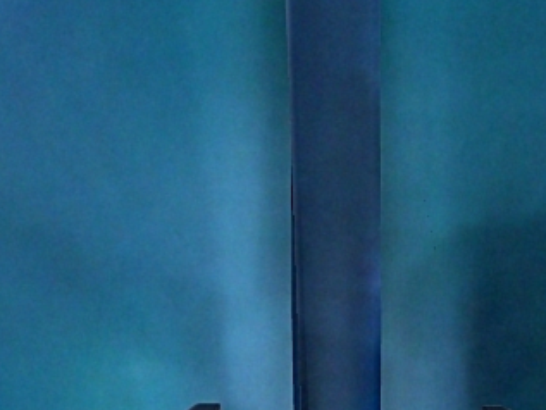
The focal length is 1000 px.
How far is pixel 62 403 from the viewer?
0.391 feet

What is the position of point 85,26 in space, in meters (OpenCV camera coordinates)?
(-0.019, -0.018, 0.103)

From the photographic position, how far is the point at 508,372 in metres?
0.114

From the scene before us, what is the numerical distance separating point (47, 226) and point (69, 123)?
0.040ft

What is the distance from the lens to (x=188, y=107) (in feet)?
0.347

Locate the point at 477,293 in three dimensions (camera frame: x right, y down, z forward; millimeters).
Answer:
(23, 10, 111)

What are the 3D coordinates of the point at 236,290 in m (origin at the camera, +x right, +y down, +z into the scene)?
(-0.004, 0.010, 0.113)

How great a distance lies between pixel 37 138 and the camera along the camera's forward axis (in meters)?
0.108

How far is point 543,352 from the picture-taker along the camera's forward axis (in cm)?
11.3

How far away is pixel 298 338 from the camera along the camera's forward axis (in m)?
0.109

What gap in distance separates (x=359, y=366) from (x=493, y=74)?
3.4cm

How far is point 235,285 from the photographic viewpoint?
11.2 centimetres

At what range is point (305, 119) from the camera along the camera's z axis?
102 millimetres

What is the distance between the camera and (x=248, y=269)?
0.112 meters
